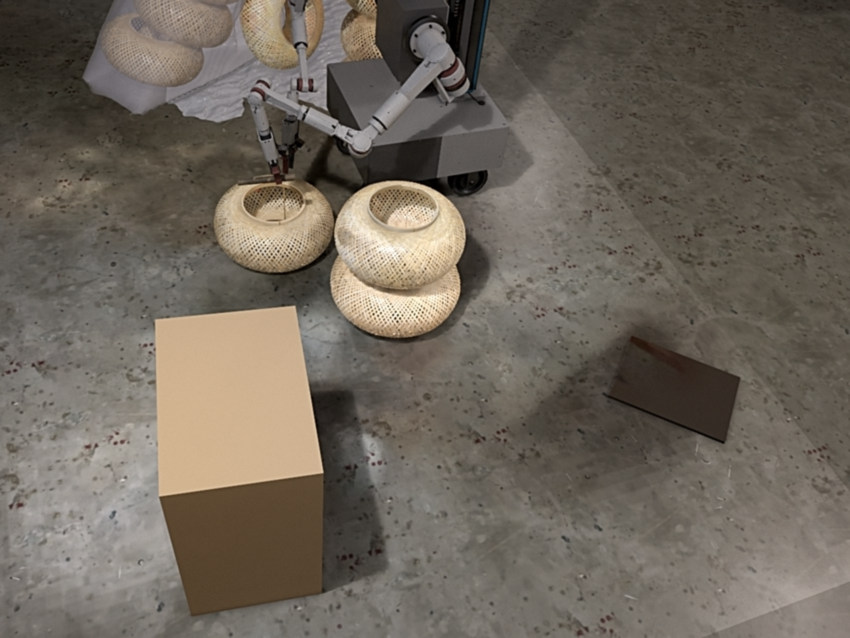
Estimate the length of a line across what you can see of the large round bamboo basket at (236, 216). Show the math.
Actual size ≈ 45.7 cm
Edges: (215, 233), (333, 220)
Size in pixels = √((333 − 215)² + (233 − 220)²) = 119 px
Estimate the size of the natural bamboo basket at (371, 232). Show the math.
Actual size ≈ 43.0 cm
Edges: (334, 234), (465, 234)
Size in pixels = 465 − 334 = 131 px
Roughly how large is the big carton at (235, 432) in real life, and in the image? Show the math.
Actual size ≈ 77.9 cm
Edges: (224, 313), (253, 606)
Size in pixels = √((253 − 224)² + (606 − 313)²) = 294 px
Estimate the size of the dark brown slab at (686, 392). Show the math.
Actual size ≈ 39.9 cm
Edges: (619, 367), (732, 410)
Size in pixels = √((732 − 619)² + (410 − 367)²) = 121 px
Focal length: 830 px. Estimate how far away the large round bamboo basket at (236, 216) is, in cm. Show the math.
Depth = focal length × actual size ÷ size in pixels = 830 × 45.7 ÷ 119 = 318.7 cm
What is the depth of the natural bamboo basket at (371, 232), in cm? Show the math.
Depth = focal length × actual size ÷ size in pixels = 830 × 43.0 ÷ 131 = 272.4 cm
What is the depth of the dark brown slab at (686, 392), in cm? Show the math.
Depth = focal length × actual size ÷ size in pixels = 830 × 39.9 ÷ 121 = 273.7 cm
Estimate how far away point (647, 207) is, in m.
3.539
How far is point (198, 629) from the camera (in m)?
2.178
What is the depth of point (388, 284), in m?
2.762
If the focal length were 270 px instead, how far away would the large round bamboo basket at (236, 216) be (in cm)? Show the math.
Depth = focal length × actual size ÷ size in pixels = 270 × 45.7 ÷ 119 = 103.7 cm
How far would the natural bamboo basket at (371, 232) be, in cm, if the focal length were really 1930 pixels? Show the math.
Depth = focal length × actual size ÷ size in pixels = 1930 × 43.0 ÷ 131 = 633.5 cm
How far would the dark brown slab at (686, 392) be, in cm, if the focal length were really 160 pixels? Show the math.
Depth = focal length × actual size ÷ size in pixels = 160 × 39.9 ÷ 121 = 52.8 cm
